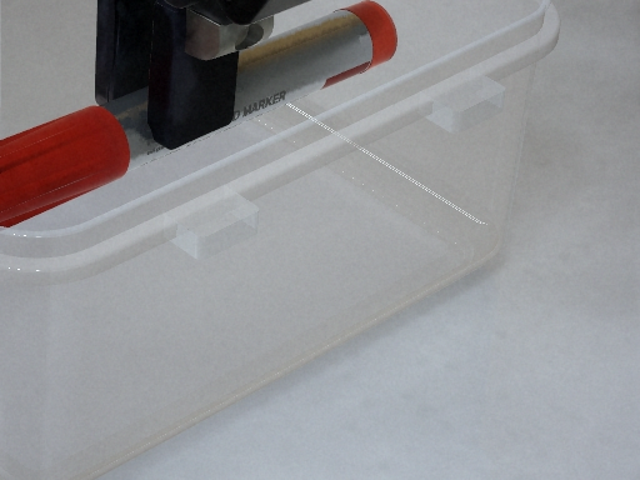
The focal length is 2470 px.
| estimated depth of point (575, 313) (cm) | 62.0 |
| measured depth of point (353, 413) (cm) | 58.1 |
| distance between point (389, 431) and point (18, 218) (cm) | 10.2 |
| depth reading for point (18, 218) (cm) | 54.5 |
| camera-to-point (395, 339) distance (cm) | 60.5 |
| Euclidean distance point (276, 436) to point (261, 50) (cm) | 9.3 |
| distance between point (395, 339) and point (353, 413) (cm) | 3.1 |
